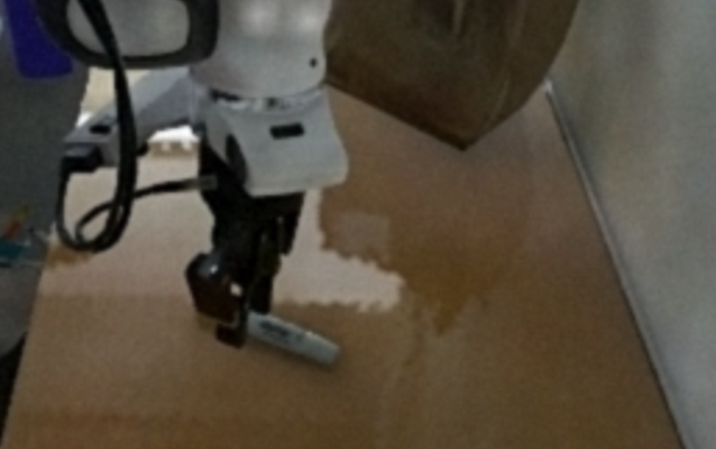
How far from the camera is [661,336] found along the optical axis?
95.1cm

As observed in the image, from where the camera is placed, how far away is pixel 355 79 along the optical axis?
1240mm

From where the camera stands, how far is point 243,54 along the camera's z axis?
2.070ft

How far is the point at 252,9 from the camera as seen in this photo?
1.998ft

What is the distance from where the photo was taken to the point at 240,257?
2.412 feet

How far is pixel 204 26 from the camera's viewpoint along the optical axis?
1.994 ft

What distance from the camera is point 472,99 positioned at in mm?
1141

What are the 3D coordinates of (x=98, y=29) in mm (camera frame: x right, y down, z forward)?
(-124, -93, 498)

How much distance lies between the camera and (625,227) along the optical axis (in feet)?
3.42

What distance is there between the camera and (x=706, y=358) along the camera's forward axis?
85.9 cm
